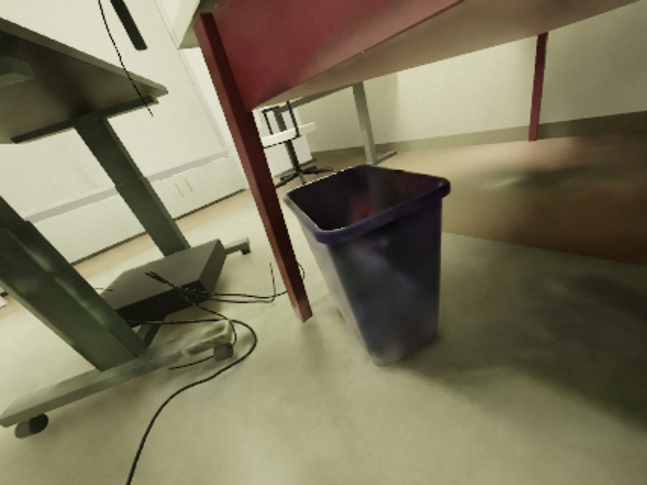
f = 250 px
How far into the scene is the blue bin seen at [381, 244], counting from the camera in centimeters? Leave out the unit.

39.5

Depth reading at pixel [135, 193] in centimeters? Leave out the unit.

105.6

How far is pixel [128, 461] from where the picture was taken in centimeters? Leave out the unit.

56.2

Tell me: pixel [555, 478] or pixel [352, 2], which is nearer the camera?

pixel [352, 2]

Pixel [541, 222] — depth in centimeters? Leave out the unit.

83.0

